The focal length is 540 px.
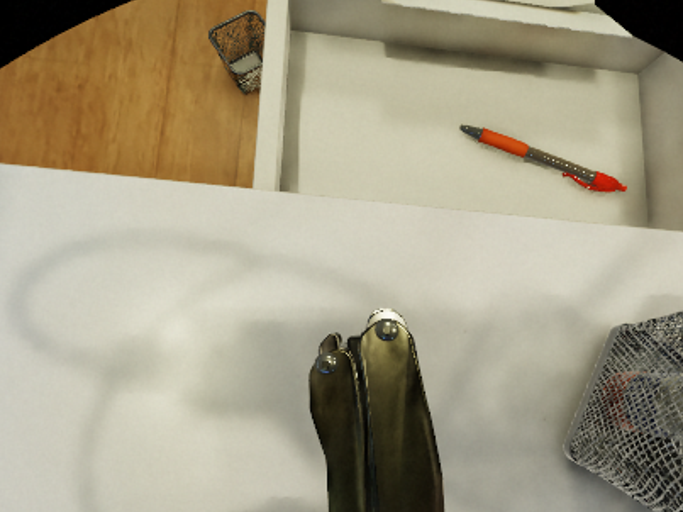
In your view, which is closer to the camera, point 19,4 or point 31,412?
point 19,4

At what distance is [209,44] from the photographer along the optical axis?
3.447 ft

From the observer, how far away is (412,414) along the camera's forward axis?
15.2 cm

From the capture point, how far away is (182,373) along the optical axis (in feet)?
0.77

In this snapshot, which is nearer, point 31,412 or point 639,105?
point 31,412

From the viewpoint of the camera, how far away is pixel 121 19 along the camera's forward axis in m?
1.04

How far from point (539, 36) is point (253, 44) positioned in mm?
765

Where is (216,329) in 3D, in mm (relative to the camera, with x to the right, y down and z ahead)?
(-53, 31, 239)

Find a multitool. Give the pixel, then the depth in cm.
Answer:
[404,468], 15.1 cm

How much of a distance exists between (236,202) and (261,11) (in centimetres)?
94.7

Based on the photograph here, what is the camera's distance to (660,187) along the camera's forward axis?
40.9 cm

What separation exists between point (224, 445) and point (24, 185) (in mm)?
138

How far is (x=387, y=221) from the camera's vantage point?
254 mm

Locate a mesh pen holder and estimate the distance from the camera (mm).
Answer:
(246,66), 1047 mm

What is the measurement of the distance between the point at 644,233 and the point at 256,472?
0.22 metres

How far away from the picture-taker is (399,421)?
153mm

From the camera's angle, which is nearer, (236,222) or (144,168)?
(236,222)

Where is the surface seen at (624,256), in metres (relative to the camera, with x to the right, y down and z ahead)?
(0.143, 0.001, 0.262)

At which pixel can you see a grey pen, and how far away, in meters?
(561, 165), 0.412 meters

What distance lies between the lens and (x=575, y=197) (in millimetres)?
419
